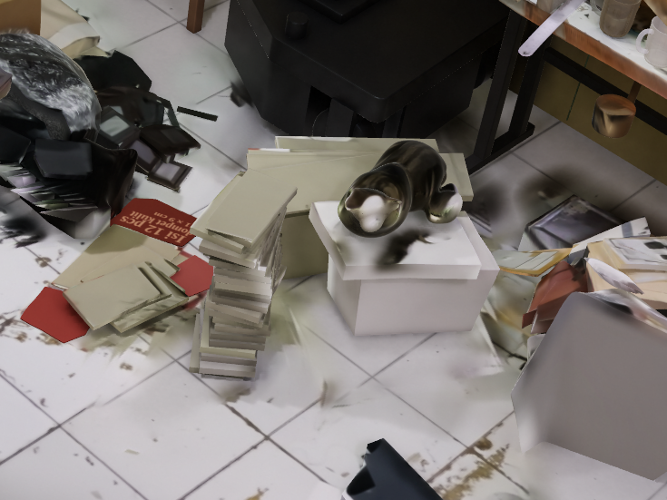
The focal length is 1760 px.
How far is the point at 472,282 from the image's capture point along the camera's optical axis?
3865mm

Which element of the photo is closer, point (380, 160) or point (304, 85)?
point (380, 160)

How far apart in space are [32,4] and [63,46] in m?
0.29

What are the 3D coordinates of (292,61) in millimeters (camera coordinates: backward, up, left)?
(-4232, 455, 98)

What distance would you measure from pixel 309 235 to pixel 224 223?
391 millimetres

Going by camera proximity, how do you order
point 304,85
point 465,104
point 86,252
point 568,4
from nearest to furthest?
1. point 568,4
2. point 86,252
3. point 304,85
4. point 465,104

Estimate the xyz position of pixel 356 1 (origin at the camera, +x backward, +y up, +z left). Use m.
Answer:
(-4.344, 0.615, -0.056)

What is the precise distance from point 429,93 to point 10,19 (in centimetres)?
102.8

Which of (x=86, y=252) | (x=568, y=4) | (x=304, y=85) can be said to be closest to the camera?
(x=568, y=4)

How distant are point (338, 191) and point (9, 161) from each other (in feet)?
2.51

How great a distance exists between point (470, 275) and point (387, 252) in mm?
193

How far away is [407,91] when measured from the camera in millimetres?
4190

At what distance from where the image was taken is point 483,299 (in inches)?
154.09

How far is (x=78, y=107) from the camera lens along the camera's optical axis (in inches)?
162.98

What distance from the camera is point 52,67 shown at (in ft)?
13.74

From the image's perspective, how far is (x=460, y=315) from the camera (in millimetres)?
3940

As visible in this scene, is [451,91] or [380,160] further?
[451,91]

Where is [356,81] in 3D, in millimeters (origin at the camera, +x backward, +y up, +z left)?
(-4151, 399, -54)

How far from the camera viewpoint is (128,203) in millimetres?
4141

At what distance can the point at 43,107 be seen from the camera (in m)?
4.09

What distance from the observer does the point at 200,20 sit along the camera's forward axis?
4.69m

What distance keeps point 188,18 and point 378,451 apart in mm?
1553

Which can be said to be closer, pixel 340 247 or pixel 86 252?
pixel 340 247
